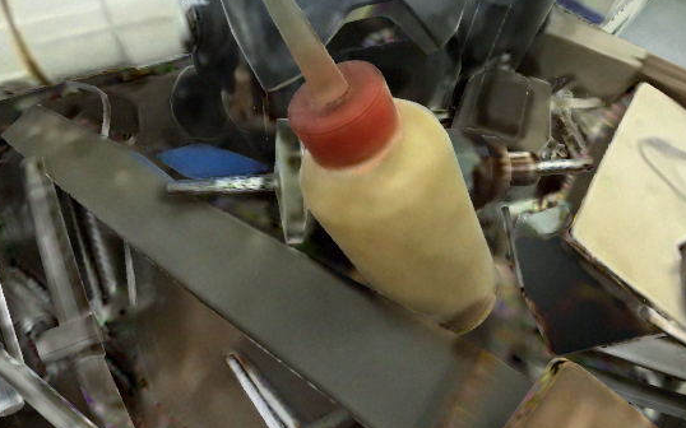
Between the long flat metal strip seen at (364, 375) and the spot at pixel (135, 64), the greater distance from the camera belongs to the spot at pixel (135, 64).
Between the spot at pixel (644, 322) and the cream rectangular board seen at (668, 175), the one lying at greater depth is the cream rectangular board seen at (668, 175).
The image puts the spot at pixel (496, 10) at a depth of 0.195 m.
Along the depth axis, the spot at pixel (469, 163) lies beyond the spot at pixel (408, 112) by 0.059 m.
The camera sees the spot at pixel (425, 287) at a depth of 0.133 m.
